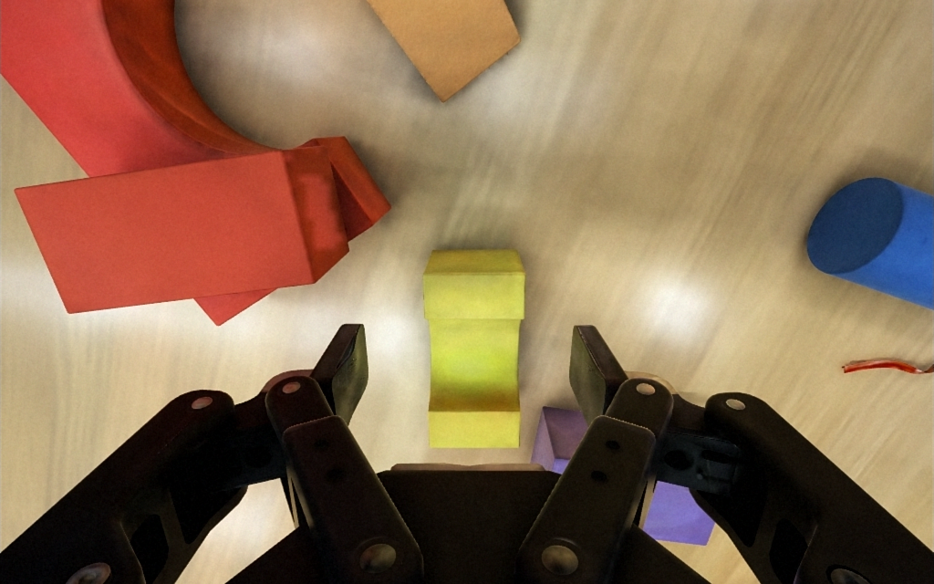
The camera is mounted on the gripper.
Q1. How far should the hand move laterally to line up with the blue cylinder block at pixel 867,213? Report lengths in inches.
A1. 5.8 right

Q2. How far ahead of your fingertips is the red string, counting only the way the gripper faces? Report lengths in inches. Digits only.
A2. 1.6

Q3. Give me the side offset to the red string, measured from the fingertips. Report lengths in inches.
A3. 7.9 right

Q4. Estimate the distance from the fingertips to the yellow block at pixel 472,307. Report lengths in inches. Digits only.
A4. 0.6

